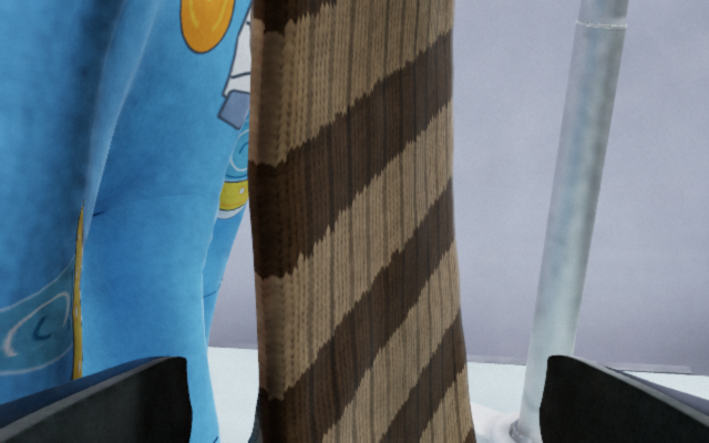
Q1. Can you measure the surface at <81, 1> to the surface at <257, 68> in centimeters? Tell me briefly.
A1. I'd say 6.3 cm.

Q2. Can you measure the surface at <37, 343> to the surface at <306, 176> in centimeters? Tell me briefly.
A2. I'd say 9.1 cm.

Q3. Can you measure the surface at <180, 388> to the surface at <90, 106> in centimeters? Tell me briefly.
A3. I'd say 5.5 cm.

Q4. How big is the depth gap between the surface at <433, 379> and the surface at <180, 388> in centimeters? Tell me briefly.
A4. The gap is 3.4 cm.

Q5. Which has the larger depth value, the surface at <257, 68> or the surface at <81, 1>? Tell me briefly.
A5. The surface at <81, 1>, I'd say.

Q6. Give the depth of the surface at <37, 343> relative to the camera. (in centimeters) Tell me briefly.
A6. Roughly 15.1 cm.

Q7. At what distance from the camera does the surface at <306, 176> appear in centimeters? Tell me briefly.
A7. Depth: 8.1 cm.

